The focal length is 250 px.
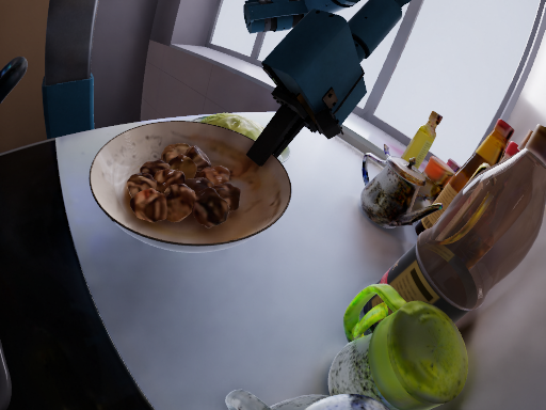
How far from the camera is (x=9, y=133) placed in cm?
94.4

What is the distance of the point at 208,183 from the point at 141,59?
73.76 inches

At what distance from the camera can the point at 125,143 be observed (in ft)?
0.733

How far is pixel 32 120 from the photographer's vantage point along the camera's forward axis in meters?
1.051

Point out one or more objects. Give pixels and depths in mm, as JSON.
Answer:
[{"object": "green lidded jar", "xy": [381, 361], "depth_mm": 126}, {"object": "yellow bottle", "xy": [427, 137], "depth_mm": 453}, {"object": "metal pot", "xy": [386, 191], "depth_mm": 379}]

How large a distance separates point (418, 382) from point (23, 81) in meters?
2.023

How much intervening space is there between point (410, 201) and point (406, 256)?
0.189 metres

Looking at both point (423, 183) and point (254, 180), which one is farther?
point (423, 183)

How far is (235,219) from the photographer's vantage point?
8.95 inches

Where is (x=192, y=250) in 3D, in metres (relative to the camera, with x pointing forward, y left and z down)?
(0.158, 0.054, 0.030)

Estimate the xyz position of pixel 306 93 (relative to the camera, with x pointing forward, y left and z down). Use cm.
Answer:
(21.9, -3.2, -10.6)

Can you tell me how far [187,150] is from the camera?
249 mm

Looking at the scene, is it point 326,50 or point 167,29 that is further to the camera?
point 167,29

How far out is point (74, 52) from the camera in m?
0.370

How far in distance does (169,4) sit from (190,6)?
18.5cm

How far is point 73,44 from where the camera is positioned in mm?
354

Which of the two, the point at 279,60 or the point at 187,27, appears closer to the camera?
the point at 279,60

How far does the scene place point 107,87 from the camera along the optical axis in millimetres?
1401
